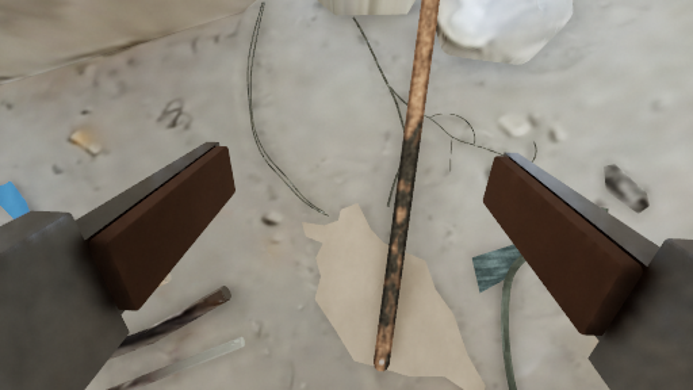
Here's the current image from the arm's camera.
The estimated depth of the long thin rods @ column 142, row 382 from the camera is 200 millimeters.
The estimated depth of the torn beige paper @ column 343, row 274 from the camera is 226 millimeters.
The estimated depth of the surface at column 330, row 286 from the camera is 225 millimeters.
